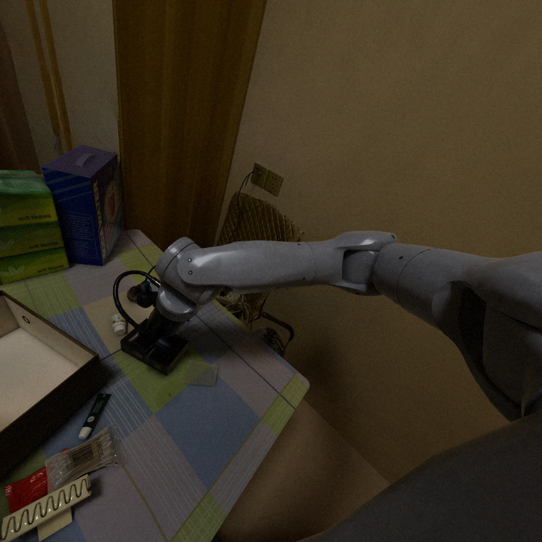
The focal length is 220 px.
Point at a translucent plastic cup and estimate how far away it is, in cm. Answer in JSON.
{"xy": [204, 373], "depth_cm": 51.7}
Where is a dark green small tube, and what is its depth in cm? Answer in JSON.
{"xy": [92, 415], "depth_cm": 41.0}
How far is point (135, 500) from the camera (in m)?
0.358
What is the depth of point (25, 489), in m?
0.319
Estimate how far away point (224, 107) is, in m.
0.887
